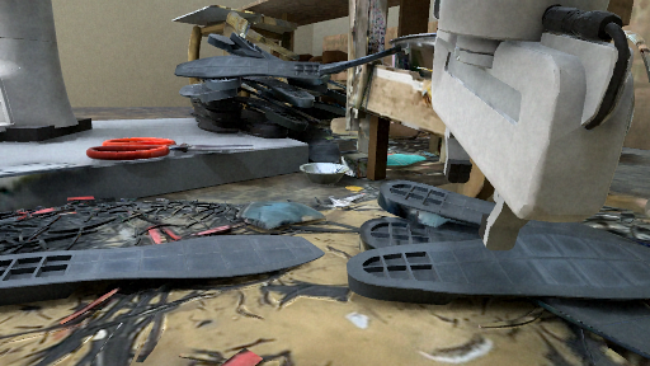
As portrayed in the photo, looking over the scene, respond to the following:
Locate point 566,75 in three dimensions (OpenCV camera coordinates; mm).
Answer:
(99, -44, 159)

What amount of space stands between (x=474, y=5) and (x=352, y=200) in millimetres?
374

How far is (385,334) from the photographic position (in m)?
0.26

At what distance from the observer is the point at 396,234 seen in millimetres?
380

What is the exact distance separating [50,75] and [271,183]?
0.41 m

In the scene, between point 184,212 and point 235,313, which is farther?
point 184,212

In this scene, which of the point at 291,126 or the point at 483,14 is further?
the point at 291,126

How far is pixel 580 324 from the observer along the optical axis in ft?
0.87

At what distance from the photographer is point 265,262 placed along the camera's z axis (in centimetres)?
34.9

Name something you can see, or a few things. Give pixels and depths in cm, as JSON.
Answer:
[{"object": "red handled shears", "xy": [135, 153], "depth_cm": 51.7}, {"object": "grey shoe sole", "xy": [207, 95], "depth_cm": 73.5}, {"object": "dark grey rubber sole", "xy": [552, 249], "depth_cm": 33.2}]

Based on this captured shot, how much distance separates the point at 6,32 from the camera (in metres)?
0.60

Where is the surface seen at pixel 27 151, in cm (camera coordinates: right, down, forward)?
(-42.9, -4.5, 55.9)

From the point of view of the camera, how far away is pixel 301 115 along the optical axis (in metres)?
0.78

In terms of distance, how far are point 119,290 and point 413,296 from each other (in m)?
0.23

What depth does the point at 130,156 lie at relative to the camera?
513mm

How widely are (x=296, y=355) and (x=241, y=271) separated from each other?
0.11 meters

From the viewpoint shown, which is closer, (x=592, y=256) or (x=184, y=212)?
(x=592, y=256)

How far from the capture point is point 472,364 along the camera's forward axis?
23.7cm
